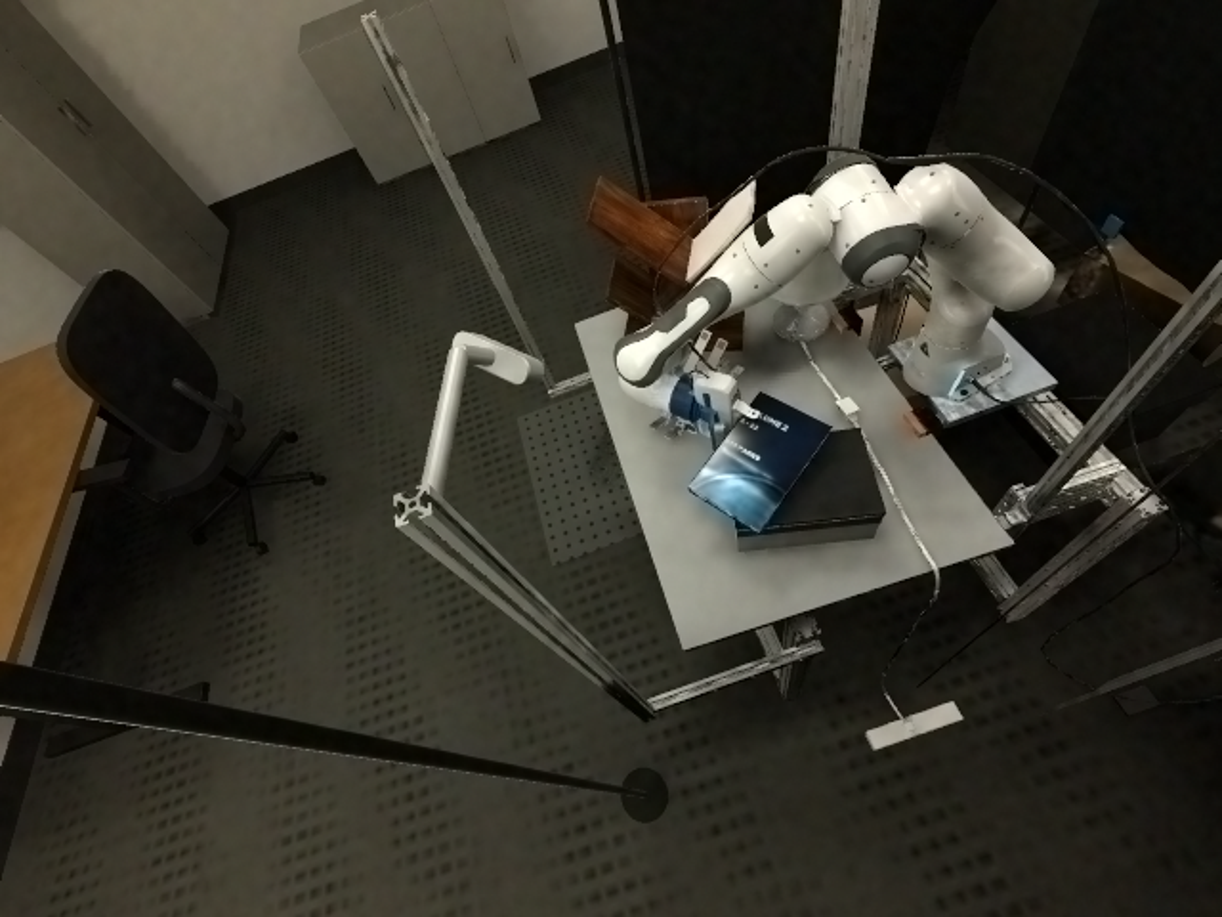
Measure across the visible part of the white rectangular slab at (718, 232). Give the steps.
True size ≈ 19.5 cm
Opposite edges: (687, 268), (754, 194)
Size in pixels = √((754 - 687)² + (268 - 194)²) = 100 px
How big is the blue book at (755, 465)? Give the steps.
True size ≈ 23.9 cm
Opposite edges: (722, 511), (796, 409)
Size in pixels = √((796 - 722)² + (511 - 409)²) = 126 px
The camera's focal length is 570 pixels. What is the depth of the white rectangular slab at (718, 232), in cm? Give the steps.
Distance = focal length · true size / size in pixels = 570 · 19.5 / 100 = 111.2 cm
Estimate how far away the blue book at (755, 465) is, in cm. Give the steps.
Distance = focal length · true size / size in pixels = 570 · 23.9 / 126 = 108.1 cm
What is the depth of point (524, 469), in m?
2.388
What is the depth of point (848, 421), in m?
1.185
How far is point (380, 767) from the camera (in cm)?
187.8
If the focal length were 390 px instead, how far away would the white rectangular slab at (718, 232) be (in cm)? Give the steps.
Distance = focal length · true size / size in pixels = 390 · 19.5 / 100 = 76.0 cm
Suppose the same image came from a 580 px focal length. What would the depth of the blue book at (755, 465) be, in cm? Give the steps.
Distance = focal length · true size / size in pixels = 580 · 23.9 / 126 = 110.0 cm
